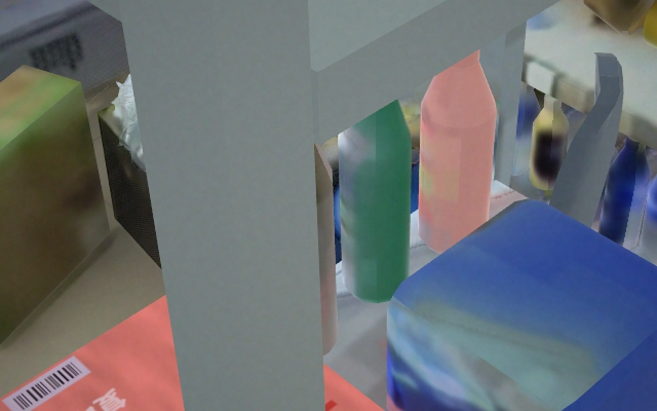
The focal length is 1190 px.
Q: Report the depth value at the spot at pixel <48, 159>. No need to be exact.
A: The camera is 210 cm from the spot at pixel <48, 159>.
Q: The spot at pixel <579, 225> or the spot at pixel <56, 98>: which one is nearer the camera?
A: The spot at pixel <579, 225> is in front.
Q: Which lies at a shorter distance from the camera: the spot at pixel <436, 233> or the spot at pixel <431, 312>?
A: The closer one is the spot at pixel <431, 312>.
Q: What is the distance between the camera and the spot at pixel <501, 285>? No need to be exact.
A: Estimated at 76 cm.
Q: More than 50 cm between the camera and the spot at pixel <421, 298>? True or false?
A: True.
